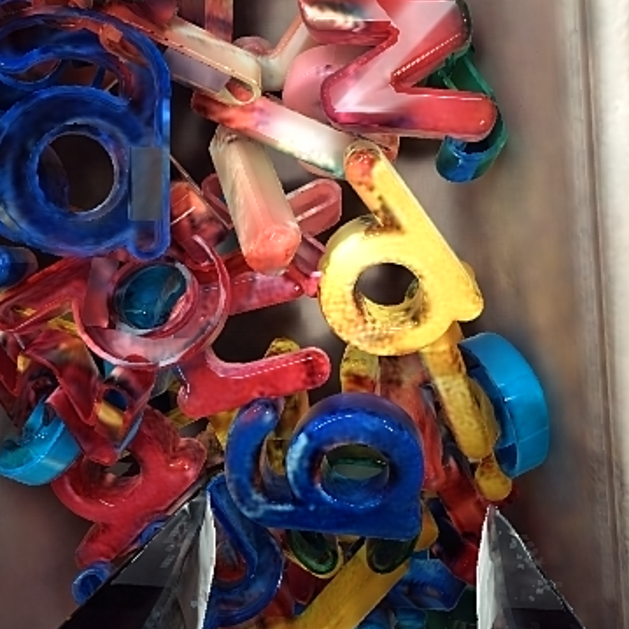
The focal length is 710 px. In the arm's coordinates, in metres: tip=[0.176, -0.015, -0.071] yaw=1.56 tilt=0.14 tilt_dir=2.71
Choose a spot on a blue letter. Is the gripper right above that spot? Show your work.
Blue letter: at (368, 505)
Going straight down, the gripper lands at: (348, 458)
Gap right in the picture ≈ 0.003 m
Gap up in the picture ≈ -0.001 m
Picture right, in the arm's axes = (cos(yaw), sin(yaw)) = (cos(1.56), sin(1.56)) = (0.011, 1.000)
Picture up, in the arm's axes = (-sin(yaw), cos(yaw)) = (-1.000, 0.011)
Move = gap right * picture right + gap up * picture up = 0.003 * (0.011, 1.000) + (-0.001) * (-1.000, 0.011) = (0.001, 0.003) m
Goal = tip + move = (0.176, -0.015) + (0.001, 0.003) = (0.177, -0.012) m
Length of the move = sqrt(0.001^2 + 0.003^2) = 0.003 m
Lined up (within 0.02 m)? 0.003 < 0.02, so yes
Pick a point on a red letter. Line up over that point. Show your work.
Red letter: at (368, 91)
Going straight down, the gripper lands at: (348, 458)
Gap right in the picture ≈ 0.001 m
Gap up in the picture ≈ 0.063 m
Picture right, in the arm's axes = (cos(yaw), sin(yaw)) = (cos(1.56), sin(1.56)) = (0.011, 1.000)
Picture up, in the arm's axes = (-sin(yaw), cos(yaw)) = (-1.000, 0.011)
Move = gap right * picture right + gap up * picture up = 0.001 * (0.011, 1.000) + 0.063 * (-1.000, 0.011) = (-0.063, 0.002) m
Goal = tip + move = (0.176, -0.015) + (-0.063, 0.002) = (0.113, -0.013) m
Length of the move = sqrt((-0.063)^2 + 0.002^2) = 0.063 m
Already lined up (within 0.02 m)? 0.063 >= 0.02, so no
